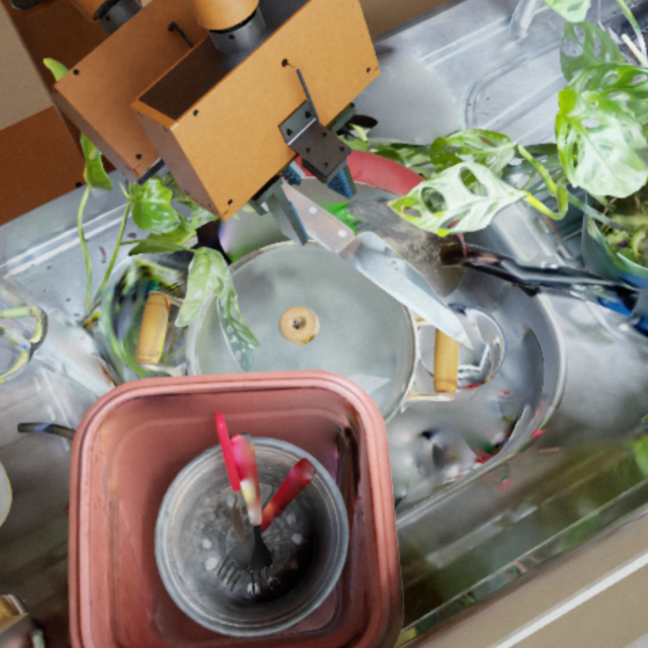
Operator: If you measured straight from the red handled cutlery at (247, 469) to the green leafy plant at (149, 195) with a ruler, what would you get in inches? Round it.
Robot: 10 in
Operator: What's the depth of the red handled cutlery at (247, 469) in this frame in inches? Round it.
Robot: 29 in
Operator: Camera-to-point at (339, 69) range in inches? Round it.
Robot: 24 in
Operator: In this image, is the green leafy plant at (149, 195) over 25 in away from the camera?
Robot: yes
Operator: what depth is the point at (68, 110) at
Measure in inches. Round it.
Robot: 27 in
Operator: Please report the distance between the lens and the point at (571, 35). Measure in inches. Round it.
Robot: 30 in
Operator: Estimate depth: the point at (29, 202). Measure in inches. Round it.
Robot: 63 in
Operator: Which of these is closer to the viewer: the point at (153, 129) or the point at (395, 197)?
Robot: the point at (153, 129)
